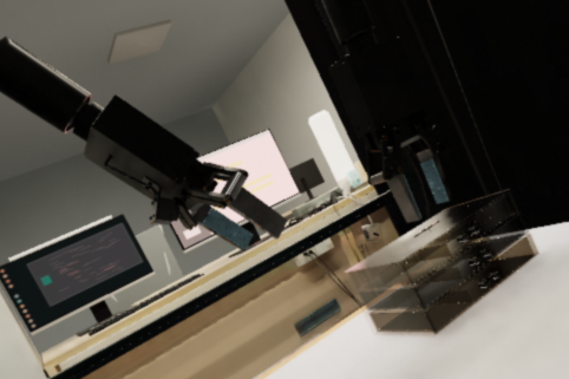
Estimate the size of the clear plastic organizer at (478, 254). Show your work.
Physical span ≈ 26.6 cm
Opposite edges: (364, 319), (526, 219)
Span in pixels = sqrt((526 - 364)^2 + (319 - 219)^2) = 190 px
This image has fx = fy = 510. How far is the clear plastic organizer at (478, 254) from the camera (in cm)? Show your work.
Distance = focal length * physical span / span in pixels = 510 * 26.6 / 190 = 71.4 cm
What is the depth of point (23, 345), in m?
1.492
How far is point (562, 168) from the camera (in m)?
1.614
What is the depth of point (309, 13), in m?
1.841
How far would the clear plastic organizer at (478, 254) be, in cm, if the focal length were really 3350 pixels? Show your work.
Distance = focal length * physical span / span in pixels = 3350 * 26.6 / 190 = 469.0 cm
